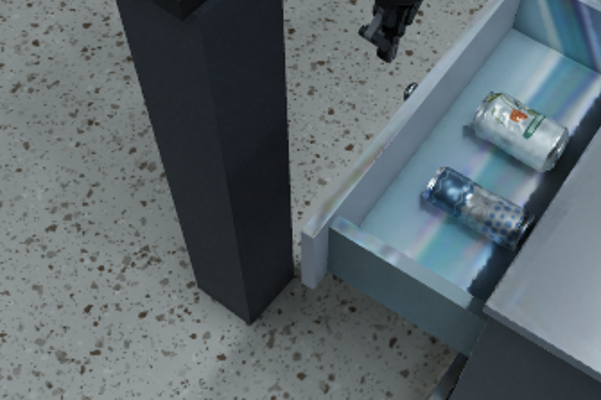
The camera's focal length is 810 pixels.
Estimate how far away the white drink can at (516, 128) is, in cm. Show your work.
Actual span ≈ 12.3 cm
Edge pixels: (479, 107), (561, 154)
Span in the image = √((561 − 479)² + (154 − 107)²) = 95 px
Distance from the camera = focal length × actual span / span in the image = 810 × 12.3 / 95 = 104.9 cm
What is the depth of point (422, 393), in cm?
160.0
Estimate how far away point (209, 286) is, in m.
1.606
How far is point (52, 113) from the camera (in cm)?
182.5
